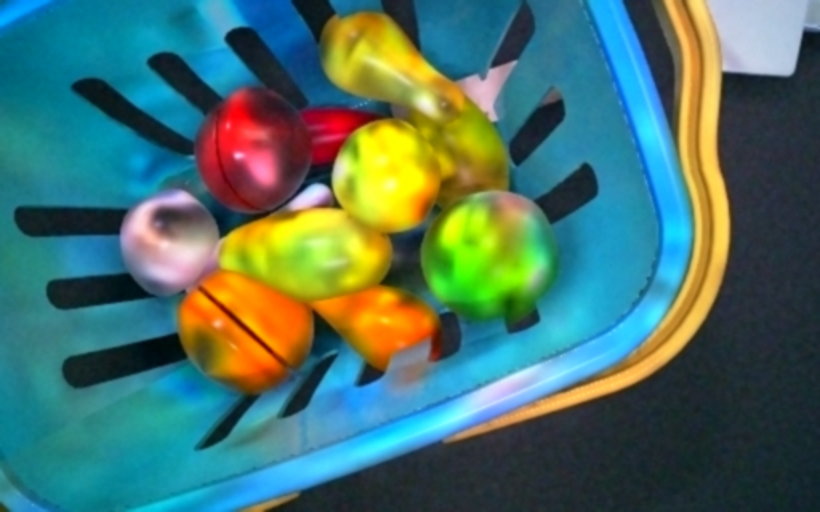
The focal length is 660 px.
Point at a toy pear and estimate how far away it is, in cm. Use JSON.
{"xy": [402, 74], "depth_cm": 27.1}
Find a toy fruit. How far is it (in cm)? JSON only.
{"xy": [260, 128], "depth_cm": 27.9}
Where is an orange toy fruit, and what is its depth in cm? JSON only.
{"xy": [255, 365], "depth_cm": 27.2}
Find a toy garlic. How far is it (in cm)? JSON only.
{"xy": [183, 237], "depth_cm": 28.3}
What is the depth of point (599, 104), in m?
0.21
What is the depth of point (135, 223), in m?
0.28
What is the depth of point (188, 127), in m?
0.31
